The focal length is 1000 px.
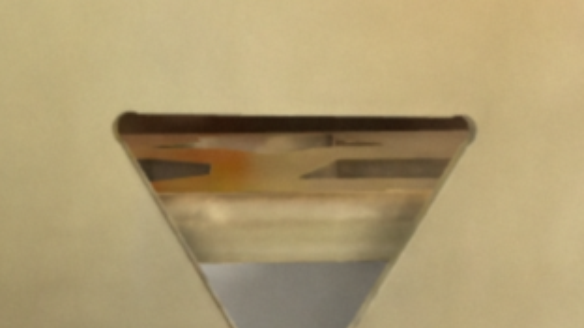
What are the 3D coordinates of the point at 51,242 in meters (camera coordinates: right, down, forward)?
(-0.033, 0.011, 0.134)

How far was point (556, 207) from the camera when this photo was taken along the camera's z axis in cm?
13.8

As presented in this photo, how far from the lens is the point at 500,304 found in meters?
0.139

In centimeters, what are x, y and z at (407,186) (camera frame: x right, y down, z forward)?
(1.7, 0.3, 14.5)

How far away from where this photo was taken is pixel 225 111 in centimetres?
13.3

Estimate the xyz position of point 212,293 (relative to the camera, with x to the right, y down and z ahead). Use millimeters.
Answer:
(-11, 18, 136)

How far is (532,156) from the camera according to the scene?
5.38 inches

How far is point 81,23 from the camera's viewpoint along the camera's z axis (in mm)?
131

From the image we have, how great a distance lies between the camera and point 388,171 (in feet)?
0.610

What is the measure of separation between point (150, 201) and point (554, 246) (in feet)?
0.183

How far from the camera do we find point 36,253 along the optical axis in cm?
13.4

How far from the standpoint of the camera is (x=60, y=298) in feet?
0.442

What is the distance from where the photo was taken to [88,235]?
0.440ft
